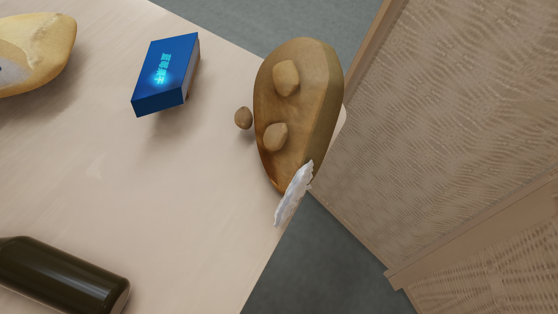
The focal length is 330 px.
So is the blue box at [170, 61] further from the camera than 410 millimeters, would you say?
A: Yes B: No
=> A
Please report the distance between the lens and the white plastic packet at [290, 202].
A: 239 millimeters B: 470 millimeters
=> B
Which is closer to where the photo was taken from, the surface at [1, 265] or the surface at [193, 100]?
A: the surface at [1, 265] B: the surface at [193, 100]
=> A
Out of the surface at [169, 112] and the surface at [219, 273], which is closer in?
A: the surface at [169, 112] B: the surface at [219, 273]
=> B
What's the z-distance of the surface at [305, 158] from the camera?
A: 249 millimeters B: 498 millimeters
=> B
